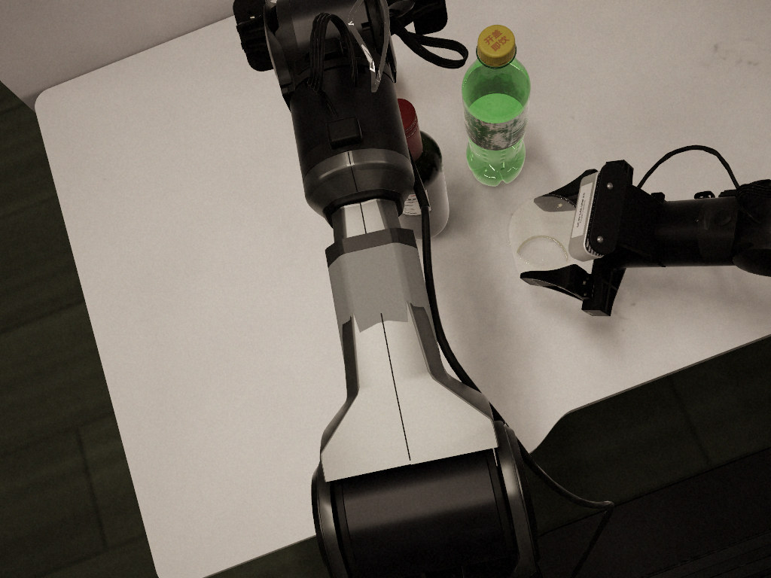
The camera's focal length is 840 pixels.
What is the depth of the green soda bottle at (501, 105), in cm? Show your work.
True size ≈ 6.0 cm
Edges: (463, 105), (529, 105)
Size in the image = 529 - 463 = 66 px
Depth = focal length × true size / size in the image = 840 × 6.0 / 66 = 76.4 cm
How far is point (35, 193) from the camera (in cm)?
183.3
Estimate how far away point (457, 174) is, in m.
0.918
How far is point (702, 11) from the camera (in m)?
0.933
